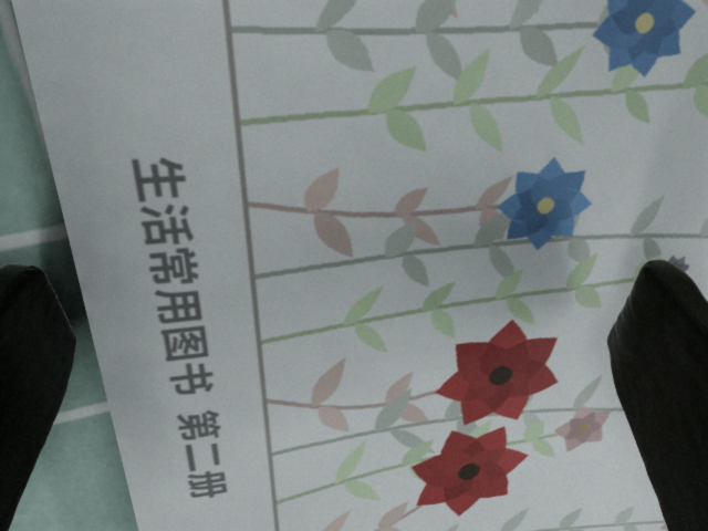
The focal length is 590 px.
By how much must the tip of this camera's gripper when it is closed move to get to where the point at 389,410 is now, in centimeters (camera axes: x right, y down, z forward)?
(1.0, 2.3, 1.2)

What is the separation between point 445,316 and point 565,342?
0.094 ft

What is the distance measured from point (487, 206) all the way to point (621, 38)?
3.4 cm

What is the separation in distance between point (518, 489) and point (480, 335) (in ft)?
0.15

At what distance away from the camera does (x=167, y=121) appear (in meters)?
0.09

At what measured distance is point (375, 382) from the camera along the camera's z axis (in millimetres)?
113

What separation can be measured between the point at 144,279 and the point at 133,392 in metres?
0.02

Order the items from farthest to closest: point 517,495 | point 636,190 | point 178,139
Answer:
point 517,495
point 636,190
point 178,139

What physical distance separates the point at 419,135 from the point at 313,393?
5.1 centimetres

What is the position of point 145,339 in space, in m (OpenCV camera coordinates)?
(-0.035, 0.012, 0.099)

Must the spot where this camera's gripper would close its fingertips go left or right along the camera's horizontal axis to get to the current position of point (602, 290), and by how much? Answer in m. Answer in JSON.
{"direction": "right", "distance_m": 0.052}

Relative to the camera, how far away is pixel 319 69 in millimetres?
87

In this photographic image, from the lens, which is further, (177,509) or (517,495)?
(517,495)

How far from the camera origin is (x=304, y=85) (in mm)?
88

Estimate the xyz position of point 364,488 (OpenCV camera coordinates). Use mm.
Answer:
(2, 47, 124)

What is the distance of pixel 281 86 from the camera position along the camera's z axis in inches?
3.42

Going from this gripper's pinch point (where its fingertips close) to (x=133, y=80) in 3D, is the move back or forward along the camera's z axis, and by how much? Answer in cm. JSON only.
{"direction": "back", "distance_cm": 2.3}

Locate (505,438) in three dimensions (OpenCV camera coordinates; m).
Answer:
(0.033, 0.038, 0.128)

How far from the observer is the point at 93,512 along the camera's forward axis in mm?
133

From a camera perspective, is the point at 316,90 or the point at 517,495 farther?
the point at 517,495

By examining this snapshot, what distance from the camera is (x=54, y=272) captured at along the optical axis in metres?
0.11

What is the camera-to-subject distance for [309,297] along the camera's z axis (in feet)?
0.34

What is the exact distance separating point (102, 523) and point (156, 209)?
8.6 cm

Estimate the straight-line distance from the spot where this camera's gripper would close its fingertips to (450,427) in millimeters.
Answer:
40

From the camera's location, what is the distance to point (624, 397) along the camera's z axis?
0.10m

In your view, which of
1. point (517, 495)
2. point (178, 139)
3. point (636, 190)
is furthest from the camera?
point (517, 495)
